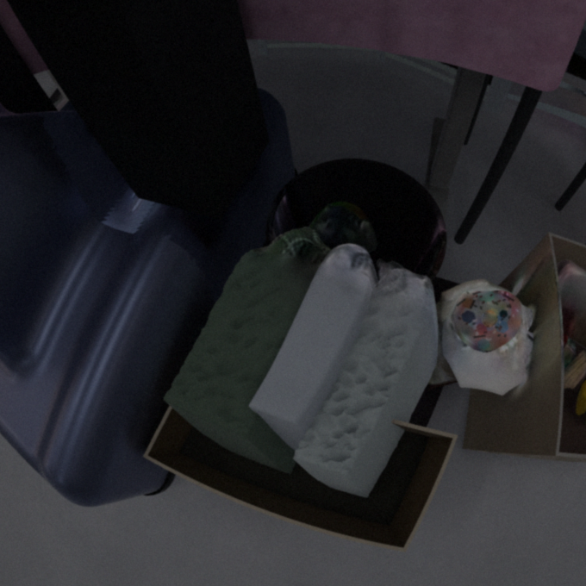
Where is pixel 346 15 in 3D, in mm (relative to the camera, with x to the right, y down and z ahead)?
(54, -267, 242)

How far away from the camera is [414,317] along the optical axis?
354mm

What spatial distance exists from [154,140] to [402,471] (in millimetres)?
519

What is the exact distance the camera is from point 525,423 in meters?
0.381

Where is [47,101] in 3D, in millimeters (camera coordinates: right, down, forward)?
(-502, -389, 473)

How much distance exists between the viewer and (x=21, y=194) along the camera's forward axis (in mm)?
291

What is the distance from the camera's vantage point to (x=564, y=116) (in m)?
0.826

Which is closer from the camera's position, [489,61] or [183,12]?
[183,12]

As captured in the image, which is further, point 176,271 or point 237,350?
point 176,271

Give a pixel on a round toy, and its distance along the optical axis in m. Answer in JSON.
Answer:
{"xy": [491, 346], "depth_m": 0.379}

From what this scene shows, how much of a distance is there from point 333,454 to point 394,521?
199 mm

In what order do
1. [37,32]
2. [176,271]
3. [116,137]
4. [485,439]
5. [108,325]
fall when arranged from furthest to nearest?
[485,439] → [176,271] → [108,325] → [116,137] → [37,32]

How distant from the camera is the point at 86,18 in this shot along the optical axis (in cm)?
15.1

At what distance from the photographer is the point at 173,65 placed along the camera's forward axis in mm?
213

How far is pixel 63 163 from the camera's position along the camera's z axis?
337 millimetres

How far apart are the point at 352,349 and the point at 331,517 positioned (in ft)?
0.796

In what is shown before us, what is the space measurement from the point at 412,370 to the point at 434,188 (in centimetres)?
61.9

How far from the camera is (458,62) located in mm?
247
